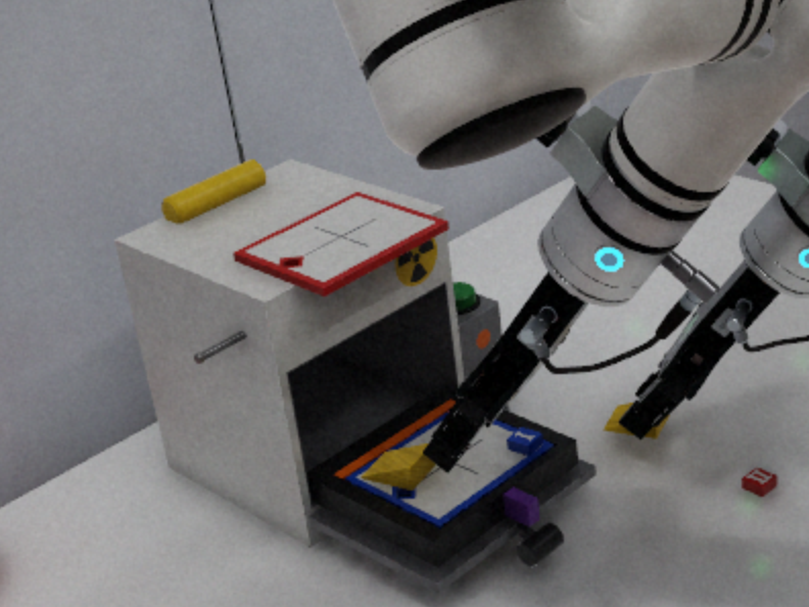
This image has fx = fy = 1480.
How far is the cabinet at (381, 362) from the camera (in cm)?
97.3
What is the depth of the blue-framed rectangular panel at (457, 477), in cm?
91.1
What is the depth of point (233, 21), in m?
1.038
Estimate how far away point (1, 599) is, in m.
0.888
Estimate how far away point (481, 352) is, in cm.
97.1
